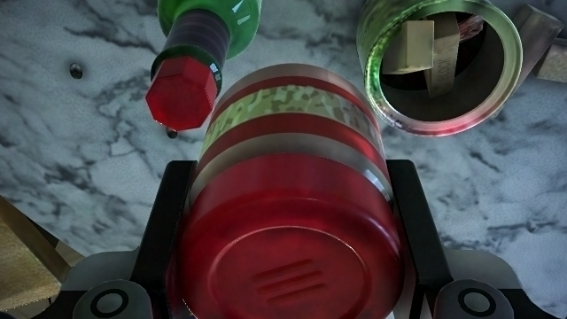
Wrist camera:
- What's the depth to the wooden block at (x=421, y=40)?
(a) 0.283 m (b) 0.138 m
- a
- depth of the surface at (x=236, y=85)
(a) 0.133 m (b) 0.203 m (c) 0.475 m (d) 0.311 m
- a
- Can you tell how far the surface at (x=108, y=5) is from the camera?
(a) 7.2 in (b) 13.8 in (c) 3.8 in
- b
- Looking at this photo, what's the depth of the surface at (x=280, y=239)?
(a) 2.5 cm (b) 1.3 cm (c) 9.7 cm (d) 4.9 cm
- c
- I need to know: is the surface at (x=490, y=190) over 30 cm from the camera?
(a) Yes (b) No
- a
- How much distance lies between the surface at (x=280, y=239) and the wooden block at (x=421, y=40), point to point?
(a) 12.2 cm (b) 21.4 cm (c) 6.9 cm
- b
